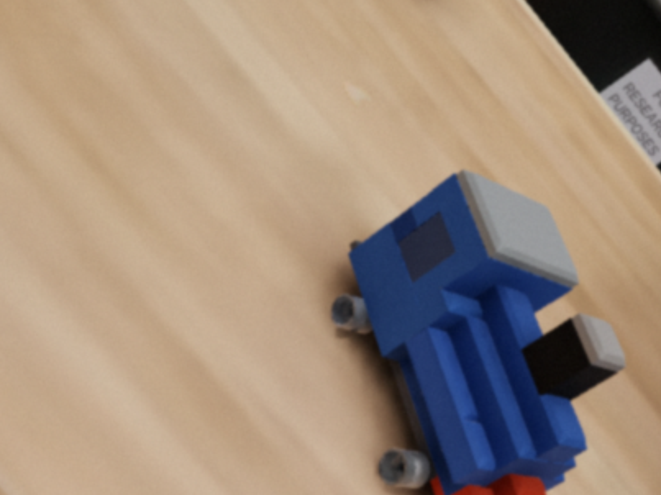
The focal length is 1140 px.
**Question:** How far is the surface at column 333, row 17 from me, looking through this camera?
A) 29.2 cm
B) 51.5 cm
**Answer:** B

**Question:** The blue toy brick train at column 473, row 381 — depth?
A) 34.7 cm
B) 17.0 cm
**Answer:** A

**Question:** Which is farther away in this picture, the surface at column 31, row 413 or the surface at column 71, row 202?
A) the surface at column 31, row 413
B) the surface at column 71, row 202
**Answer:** B

